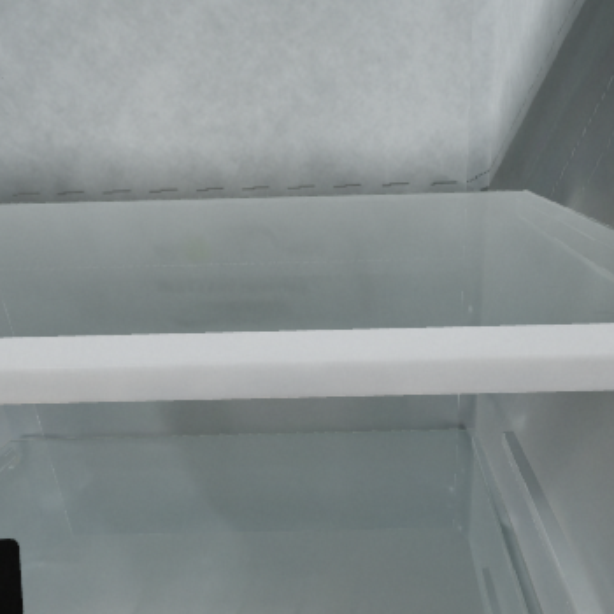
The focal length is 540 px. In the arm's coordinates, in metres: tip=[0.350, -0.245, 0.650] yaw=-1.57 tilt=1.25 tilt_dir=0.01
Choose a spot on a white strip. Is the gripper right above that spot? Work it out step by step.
White strip: at (265, 321)
Where the gripper would land: below the image
Gap right in the image ≈ -0.016 m
Gap up in the image ≈ 0.048 m
Image right, in the arm's axes = (cos(yaw), sin(yaw)) = (cos(-1.57), sin(-1.57)) = (0.001, -1.000)
Image up, in the arm's axes = (-sin(yaw), cos(yaw)) = (1.000, 0.001)
Move = gap right × image right + gap up × image up = -0.016 × (0.001, -1.000) + 0.048 × (1.000, 0.001) = (0.048, 0.016) m
Goal = tip + move = (0.350, -0.245) + (0.048, 0.016) = (0.398, -0.229) m
Length of the move = √(0.048² + 0.016²) = 0.051 m
Lined up (within 0.02 m)? 0.051 ≥ 0.02, so no
